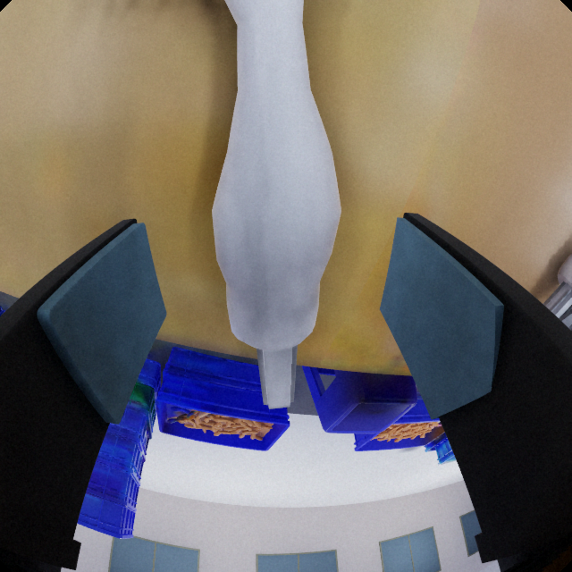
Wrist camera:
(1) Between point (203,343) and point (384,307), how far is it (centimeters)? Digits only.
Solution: 11.7
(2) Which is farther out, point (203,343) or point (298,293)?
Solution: point (203,343)
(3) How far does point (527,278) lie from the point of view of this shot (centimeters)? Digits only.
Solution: 13.5
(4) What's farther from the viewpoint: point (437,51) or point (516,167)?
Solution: point (516,167)
